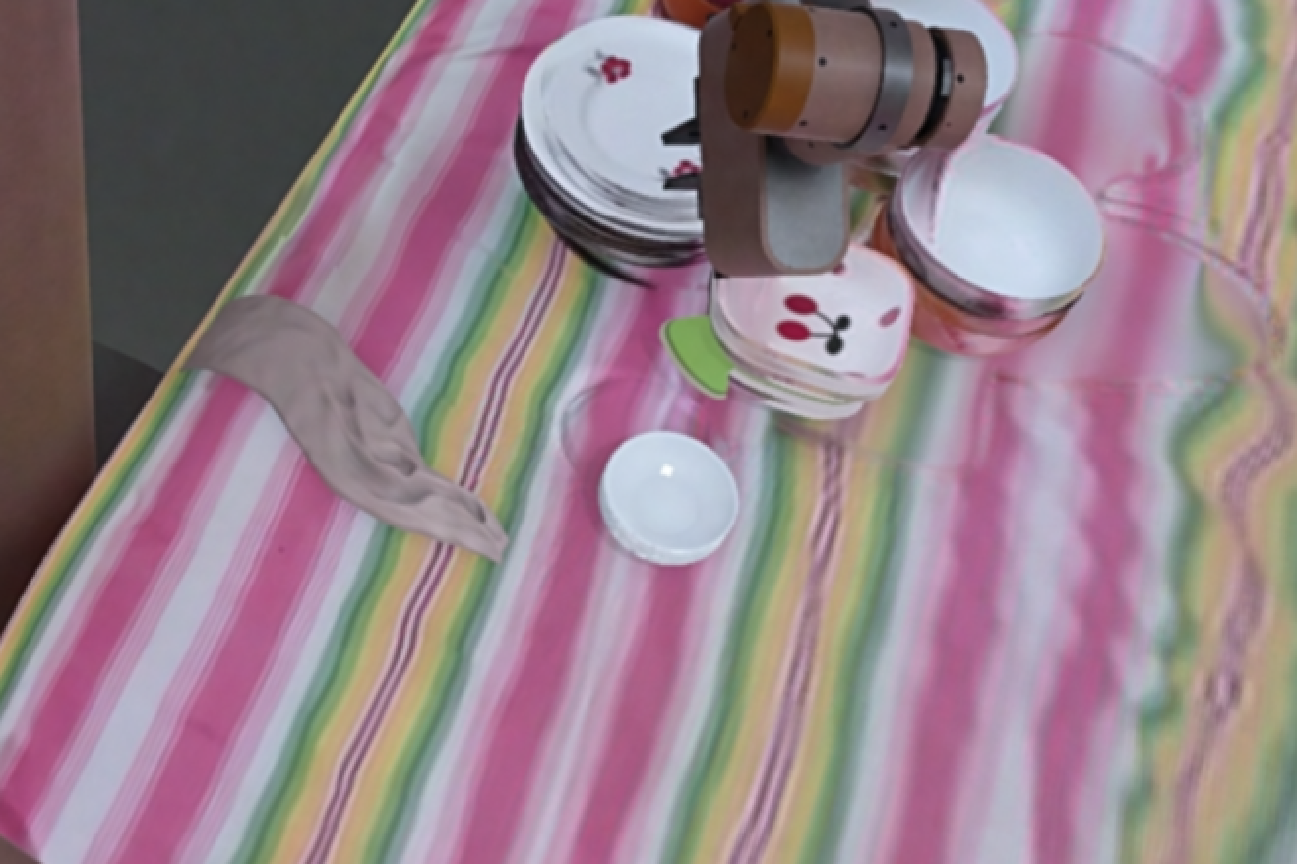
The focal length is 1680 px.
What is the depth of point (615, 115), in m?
1.087
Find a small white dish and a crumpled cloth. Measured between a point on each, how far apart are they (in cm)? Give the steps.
Small white dish: pixel (646, 496), depth ≈ 97.2 cm
Crumpled cloth: pixel (248, 351), depth ≈ 99.6 cm
Difference across the image ≈ 24.7 cm
Depth difference = 99.6 − 97.2 = 2.4 cm
Straight-line distance = √(difference across the image² + depth difference²) = √(24.7² + 2.4²) = 24.8 cm
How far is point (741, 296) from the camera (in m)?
1.020
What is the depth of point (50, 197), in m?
0.948
